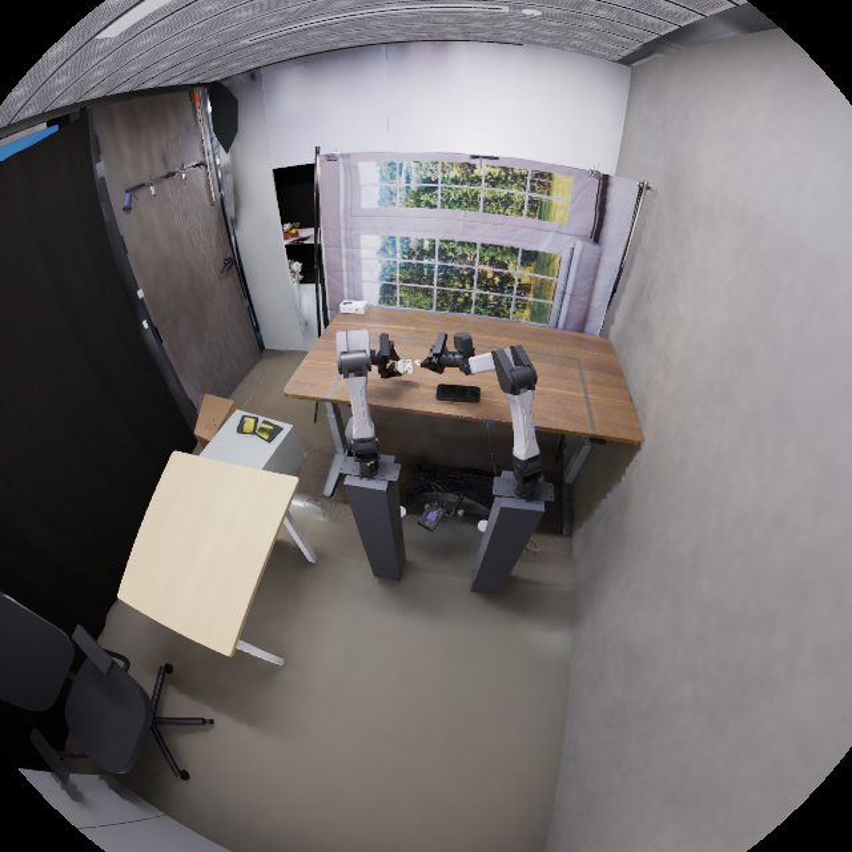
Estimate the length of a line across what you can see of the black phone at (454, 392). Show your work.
Physical span ~ 16.9 cm
Endpoints: (436, 391), (480, 395)
Span in pixels = sqrt((480 - 436)**2 + (395 - 391)**2) = 44 px
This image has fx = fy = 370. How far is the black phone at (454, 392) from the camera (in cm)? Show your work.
Depth = focal length * physical span / span in pixels = 370 * 16.9 / 44 = 142.1 cm
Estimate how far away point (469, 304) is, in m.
1.816
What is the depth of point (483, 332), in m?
1.756
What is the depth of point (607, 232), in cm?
139.5
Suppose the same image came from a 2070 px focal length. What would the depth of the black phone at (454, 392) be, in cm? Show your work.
Depth = focal length * physical span / span in pixels = 2070 * 16.9 / 44 = 795.1 cm
